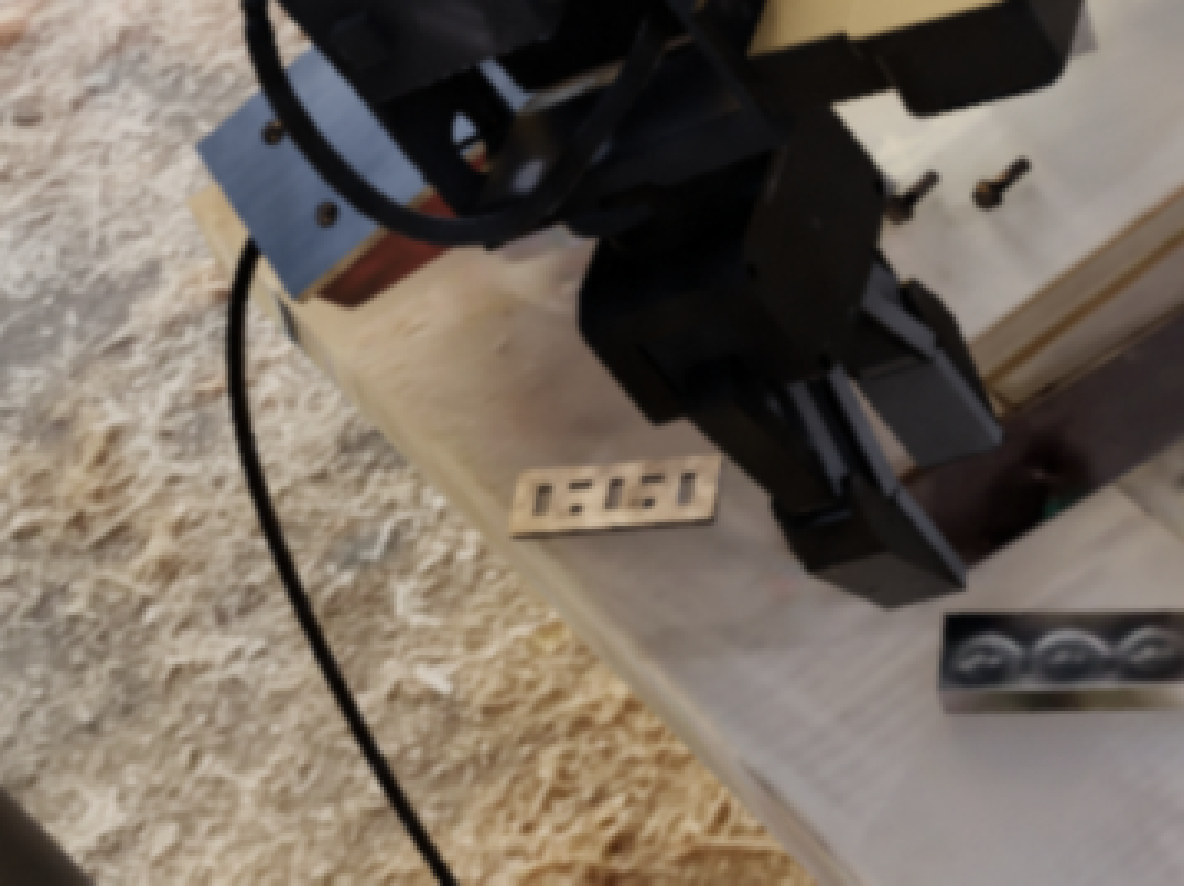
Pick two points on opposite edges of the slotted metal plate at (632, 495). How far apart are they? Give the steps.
Physical span: about 6.9 cm
Edge pixels: (513, 505), (720, 489)
Span in the image = sqrt((720 - 513)^2 + (505 - 489)^2) = 208 px
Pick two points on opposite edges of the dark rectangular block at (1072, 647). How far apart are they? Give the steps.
Physical span: about 3.0 cm
Edge pixels: (1072, 612), (1073, 710)
Span in the image = sqrt((1073 - 1072)^2 + (710 - 612)^2) = 98 px
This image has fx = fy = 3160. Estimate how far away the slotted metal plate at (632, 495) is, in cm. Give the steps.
Distance from the camera = focal length * physical span / span in the image = 3160 * 6.9 / 208 = 104.8 cm
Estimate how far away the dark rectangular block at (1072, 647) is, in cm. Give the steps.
Distance from the camera = focal length * physical span / span in the image = 3160 * 3.0 / 98 = 96.7 cm
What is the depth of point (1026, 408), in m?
0.997
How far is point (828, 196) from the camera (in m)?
0.830
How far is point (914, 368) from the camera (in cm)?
88.5
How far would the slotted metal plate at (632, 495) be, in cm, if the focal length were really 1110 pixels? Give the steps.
Distance from the camera = focal length * physical span / span in the image = 1110 * 6.9 / 208 = 36.8 cm
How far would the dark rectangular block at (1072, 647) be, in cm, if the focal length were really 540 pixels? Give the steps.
Distance from the camera = focal length * physical span / span in the image = 540 * 3.0 / 98 = 16.5 cm
